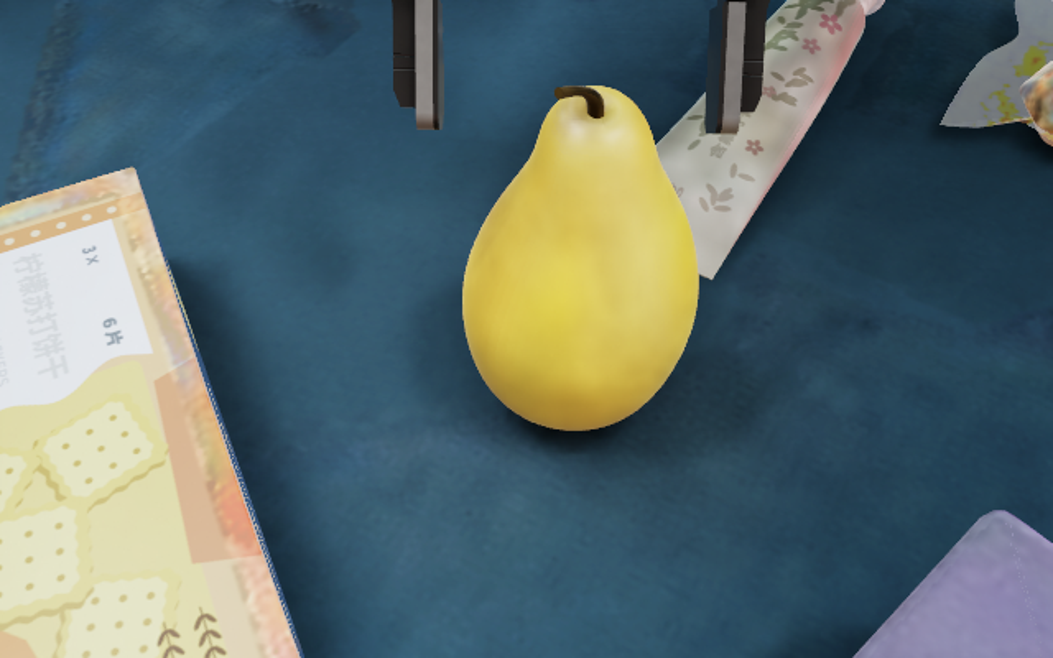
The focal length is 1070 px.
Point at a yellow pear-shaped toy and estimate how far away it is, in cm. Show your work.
Location: (619, 306)
Endpoints: (516, 412), (656, 151)
Span in the image = √((656 - 516)² + (412 - 151)²) = 296 px
Real span ≈ 9.1 cm
Depth = focal length · real span / span in the image = 1070 · 9.1 / 296 = 32.9 cm
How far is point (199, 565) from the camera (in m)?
0.270
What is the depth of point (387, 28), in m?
0.480
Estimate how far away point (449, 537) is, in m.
0.326
